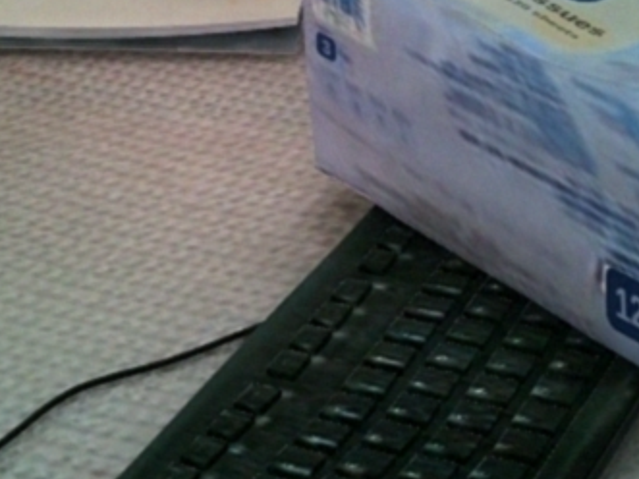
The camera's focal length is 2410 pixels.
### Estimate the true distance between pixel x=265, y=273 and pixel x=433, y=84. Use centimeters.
11.2 cm

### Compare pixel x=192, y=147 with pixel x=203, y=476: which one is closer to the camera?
pixel x=203, y=476

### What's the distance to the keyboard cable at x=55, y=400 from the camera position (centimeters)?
86.8 cm

